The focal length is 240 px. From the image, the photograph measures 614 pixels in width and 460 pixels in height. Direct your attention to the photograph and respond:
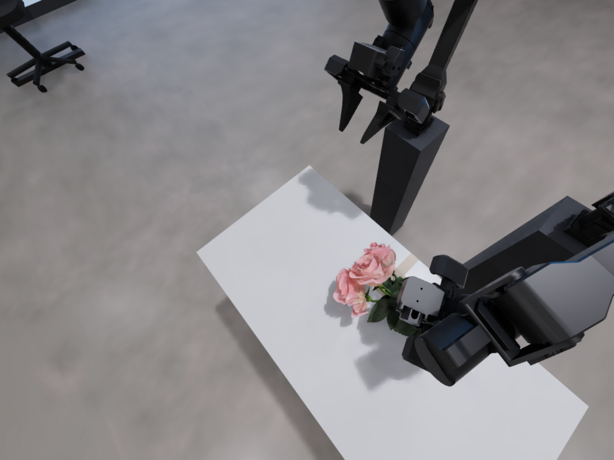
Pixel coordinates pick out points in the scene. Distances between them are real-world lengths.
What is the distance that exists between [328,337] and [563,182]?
1769 mm

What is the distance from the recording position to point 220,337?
1.296 metres

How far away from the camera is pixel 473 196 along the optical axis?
137.5cm

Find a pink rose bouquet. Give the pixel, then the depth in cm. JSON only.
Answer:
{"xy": [377, 270], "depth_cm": 43.4}

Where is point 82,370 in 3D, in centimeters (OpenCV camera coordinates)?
(-111.8, 70.7, 134.9)

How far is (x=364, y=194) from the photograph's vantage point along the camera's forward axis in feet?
4.923

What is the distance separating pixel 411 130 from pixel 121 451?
69.92 inches

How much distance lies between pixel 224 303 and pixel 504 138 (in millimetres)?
2040

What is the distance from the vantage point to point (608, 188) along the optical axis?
125.7cm

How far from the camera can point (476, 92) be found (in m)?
1.704

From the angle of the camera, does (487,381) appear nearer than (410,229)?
Yes

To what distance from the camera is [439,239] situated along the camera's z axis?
1306 millimetres

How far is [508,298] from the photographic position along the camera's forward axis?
227mm

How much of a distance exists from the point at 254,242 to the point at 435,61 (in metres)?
0.630

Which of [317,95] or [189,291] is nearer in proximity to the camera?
[189,291]

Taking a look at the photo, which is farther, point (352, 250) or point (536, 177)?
point (536, 177)

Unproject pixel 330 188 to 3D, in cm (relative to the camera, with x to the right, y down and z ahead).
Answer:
(7.1, -11.8, 68.4)

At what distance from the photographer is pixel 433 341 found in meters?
0.258
